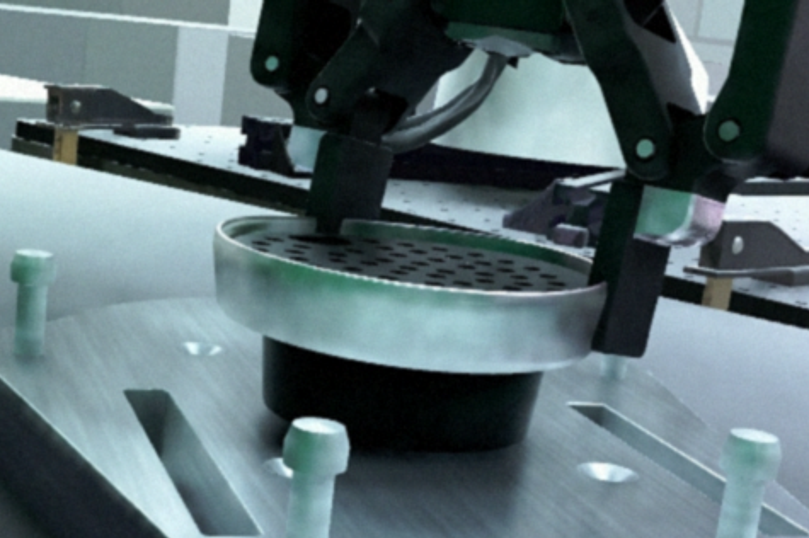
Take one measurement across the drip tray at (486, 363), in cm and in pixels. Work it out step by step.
Real size ≈ 7.3 cm
Edges: (216, 302), (543, 377)
Size in the image = √((543 - 216)² + (377 - 302)²) = 335 px
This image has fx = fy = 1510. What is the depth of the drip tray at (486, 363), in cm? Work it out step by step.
Distance = focal length · real size / size in the image = 1510 · 7.3 / 335 = 32.9 cm
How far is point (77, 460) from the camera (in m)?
0.295
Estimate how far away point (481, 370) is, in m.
0.303
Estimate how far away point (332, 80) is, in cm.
36.7
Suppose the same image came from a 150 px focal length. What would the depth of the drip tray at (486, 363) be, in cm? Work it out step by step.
Distance = focal length · real size / size in the image = 150 · 7.3 / 335 = 3.3 cm
